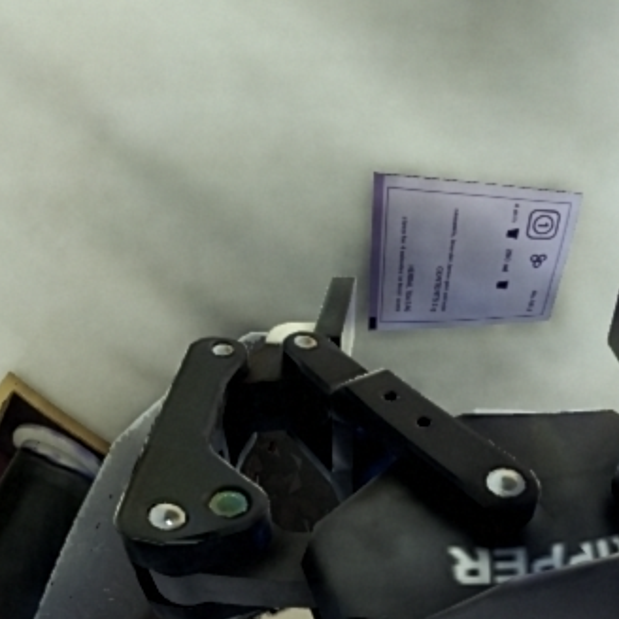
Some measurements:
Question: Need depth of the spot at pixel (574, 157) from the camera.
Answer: 15.3 centimetres.

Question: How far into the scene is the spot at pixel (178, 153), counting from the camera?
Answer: 17.8 centimetres or so.

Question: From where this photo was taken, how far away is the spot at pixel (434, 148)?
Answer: Looks like 16.1 centimetres.

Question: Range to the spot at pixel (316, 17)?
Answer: About 14.0 centimetres from the camera.

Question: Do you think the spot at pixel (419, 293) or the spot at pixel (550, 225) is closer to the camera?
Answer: The spot at pixel (550, 225), I think.

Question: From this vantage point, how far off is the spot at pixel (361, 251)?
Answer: 19.2 centimetres from the camera.

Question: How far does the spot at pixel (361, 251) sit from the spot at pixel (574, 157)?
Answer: Approximately 8.7 centimetres.

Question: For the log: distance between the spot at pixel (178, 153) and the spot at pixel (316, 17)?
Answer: Roughly 7.2 centimetres in a straight line.

